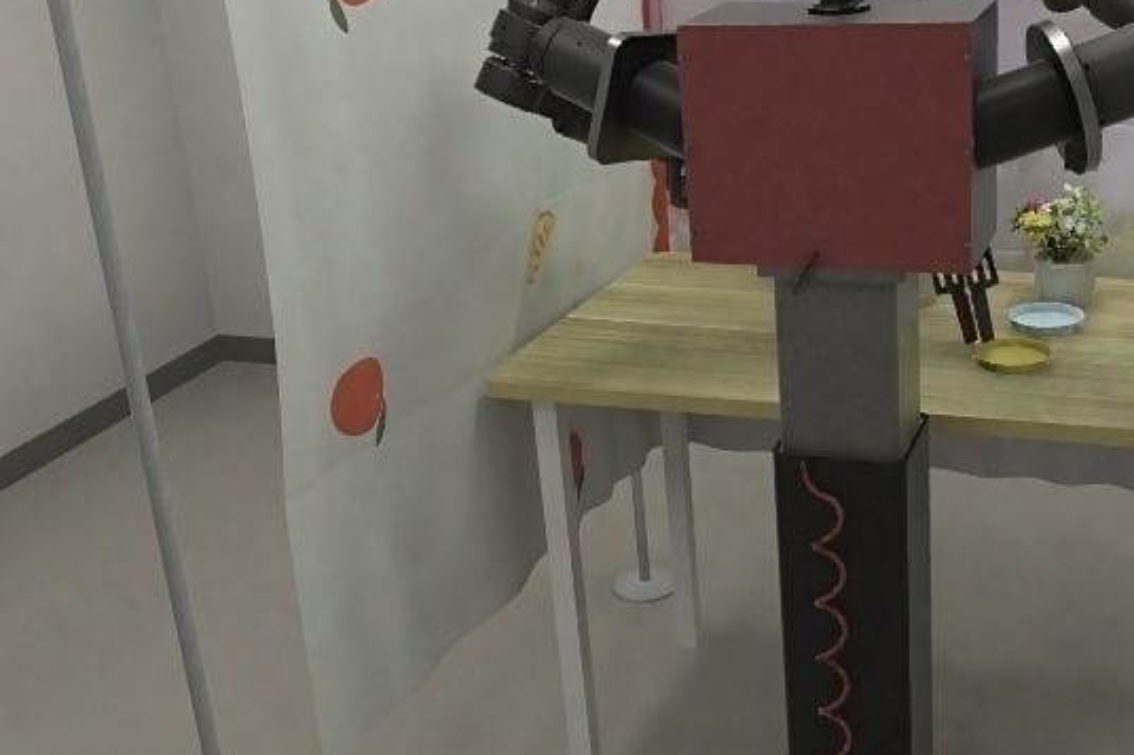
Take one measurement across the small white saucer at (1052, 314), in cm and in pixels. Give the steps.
Real span ≈ 10.4 cm
Edge pixels: (1009, 319), (1082, 319)
Span in pixels = 1082 − 1009 = 73 px
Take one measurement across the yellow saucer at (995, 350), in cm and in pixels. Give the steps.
Real span ≈ 10.6 cm
Edge pixels: (973, 355), (1051, 355)
Span in pixels = 1051 − 973 = 78 px
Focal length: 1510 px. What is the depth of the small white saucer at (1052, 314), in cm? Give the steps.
Depth = focal length × real span / span in pixels = 1510 × 10.4 / 73 = 215.1 cm
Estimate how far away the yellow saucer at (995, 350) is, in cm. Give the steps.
Depth = focal length × real span / span in pixels = 1510 × 10.6 / 78 = 205.2 cm
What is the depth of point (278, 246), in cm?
170.7
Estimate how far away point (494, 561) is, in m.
2.255
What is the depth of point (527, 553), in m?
2.372
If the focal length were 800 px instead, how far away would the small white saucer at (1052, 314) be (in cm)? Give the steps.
Depth = focal length × real span / span in pixels = 800 × 10.4 / 73 = 114.0 cm
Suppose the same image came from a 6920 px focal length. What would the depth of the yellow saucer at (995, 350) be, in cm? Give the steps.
Depth = focal length × real span / span in pixels = 6920 × 10.6 / 78 = 940.4 cm
